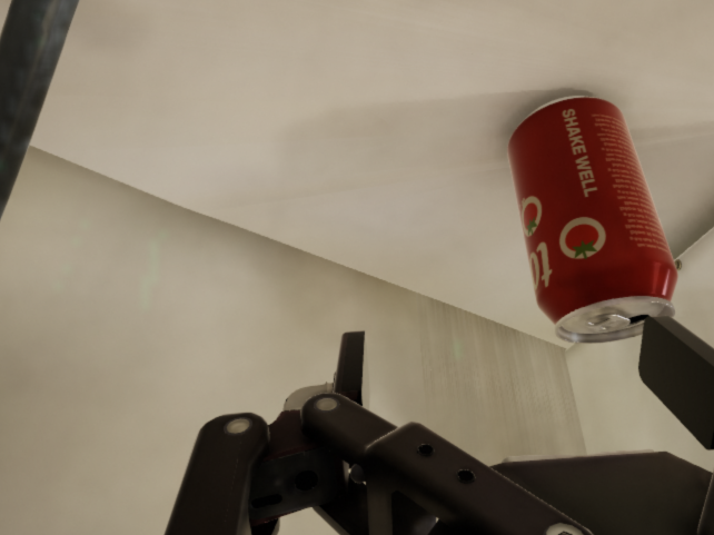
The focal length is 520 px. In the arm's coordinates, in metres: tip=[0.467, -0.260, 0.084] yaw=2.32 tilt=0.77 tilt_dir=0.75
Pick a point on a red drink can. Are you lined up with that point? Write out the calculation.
Red drink can: at (593, 214)
Spot straight below the gripper: (447, 31)
Offset right in the picture ≈ 0.062 m
Offset up in the picture ≈ -0.039 m
Picture right, in the arm's axes = (cos(yaw), sin(yaw)) = (cos(2.32), sin(2.32)) = (-0.681, 0.732)
Picture up, in the arm's axes = (-sin(yaw), cos(yaw)) = (-0.732, -0.681)
Move = offset right · picture right + offset up · picture up = 0.062 · (-0.681, 0.732) + (-0.039) · (-0.732, -0.681) = (-0.014, 0.072) m
New position = tip + move = (0.467, -0.260) + (-0.014, 0.072) = (0.453, -0.188) m
Length of the move = √((-0.014)² + 0.072²) = 0.073 m
Lined up (within 0.02 m)? 0.073 ≥ 0.02, so no
